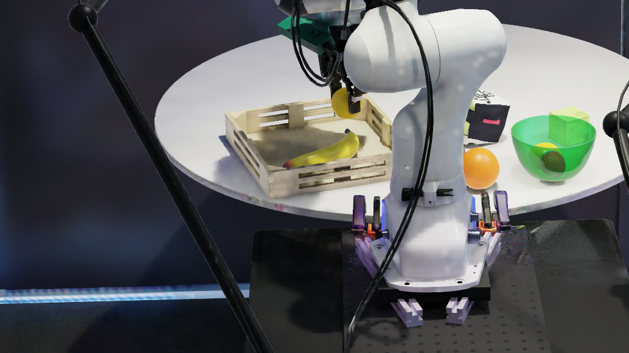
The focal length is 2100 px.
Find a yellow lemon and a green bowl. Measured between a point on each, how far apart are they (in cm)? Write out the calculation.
Yellow lemon: pixel (340, 99), depth ≈ 383.7 cm
Green bowl: pixel (551, 167), depth ≈ 370.0 cm
Difference in the image plane ≈ 38.5 cm
Depth difference = 383.7 - 370.0 = 13.7 cm
Straight-line distance = √(difference in the image plane² + depth difference²) = √(38.5² + 13.7²) = 40.9 cm
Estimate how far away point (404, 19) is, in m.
3.107
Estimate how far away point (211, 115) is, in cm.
410.2
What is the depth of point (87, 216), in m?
4.929
